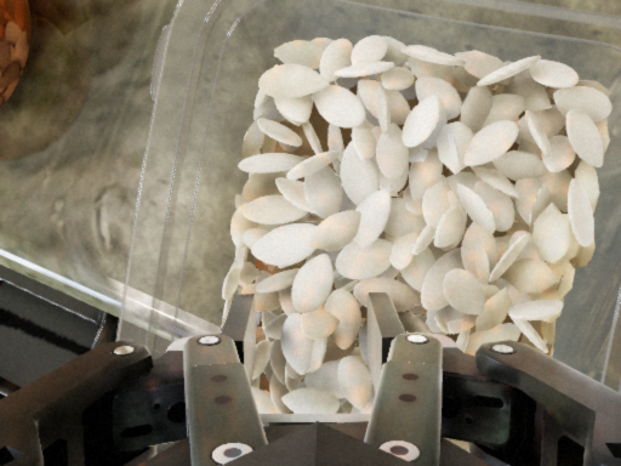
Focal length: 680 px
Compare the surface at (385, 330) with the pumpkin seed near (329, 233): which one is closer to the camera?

surface at (385, 330)

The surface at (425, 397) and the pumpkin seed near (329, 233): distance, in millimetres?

85

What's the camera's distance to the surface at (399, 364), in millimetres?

135

